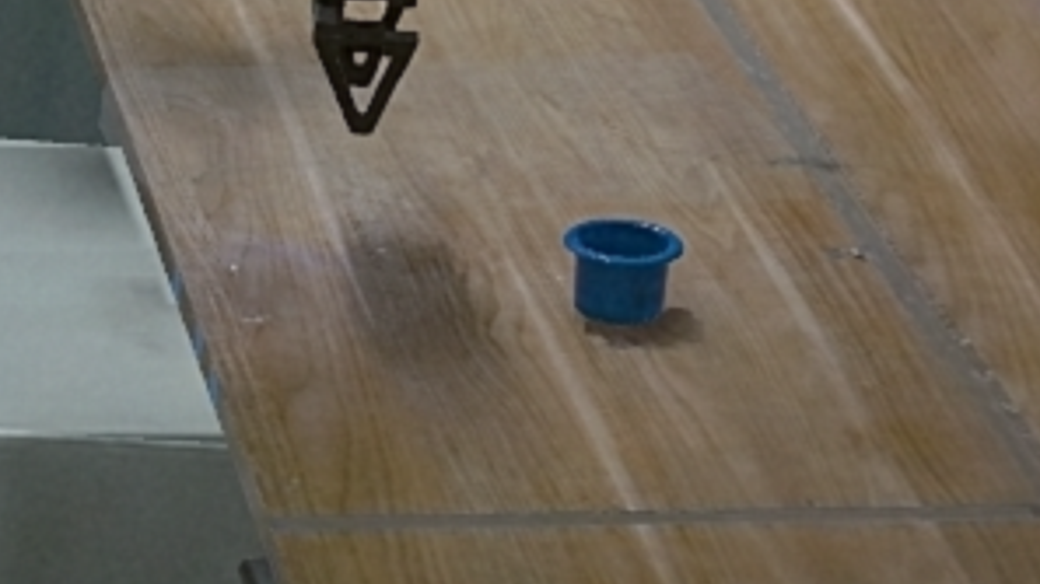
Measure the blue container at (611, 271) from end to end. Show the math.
Physical span ≈ 5.9 cm
Edges: (575, 271), (667, 271)
Apparent span = 667 − 575 = 92 px
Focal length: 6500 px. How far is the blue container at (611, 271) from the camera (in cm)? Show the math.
Depth = focal length × physical span ÷ apparent span = 6500 × 5.9 ÷ 92 = 416.8 cm
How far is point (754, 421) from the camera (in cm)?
403.4
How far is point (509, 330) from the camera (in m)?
4.141
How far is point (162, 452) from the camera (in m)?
5.326
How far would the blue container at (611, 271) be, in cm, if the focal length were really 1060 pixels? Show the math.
Depth = focal length × physical span ÷ apparent span = 1060 × 5.9 ÷ 92 = 68.0 cm
